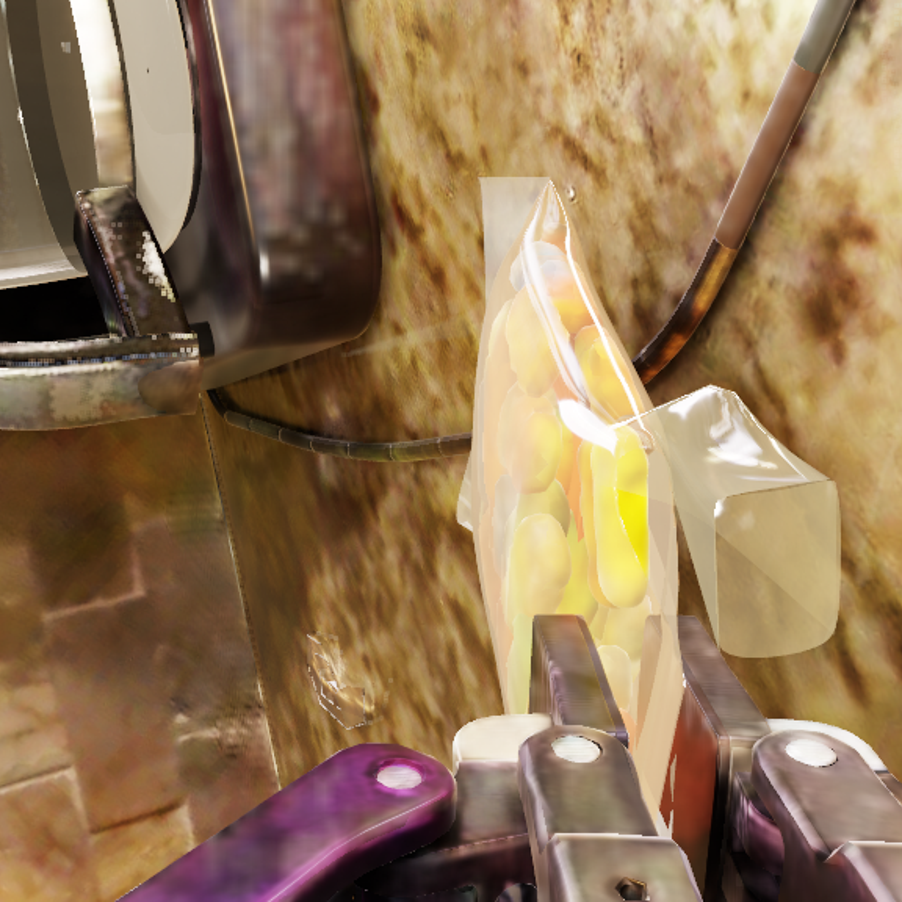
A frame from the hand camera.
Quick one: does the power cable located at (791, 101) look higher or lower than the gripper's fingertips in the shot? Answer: Higher.
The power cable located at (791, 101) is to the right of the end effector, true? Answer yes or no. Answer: Yes.
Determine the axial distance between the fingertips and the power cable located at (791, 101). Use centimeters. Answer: 5.4
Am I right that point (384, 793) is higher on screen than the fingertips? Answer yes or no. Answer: No.
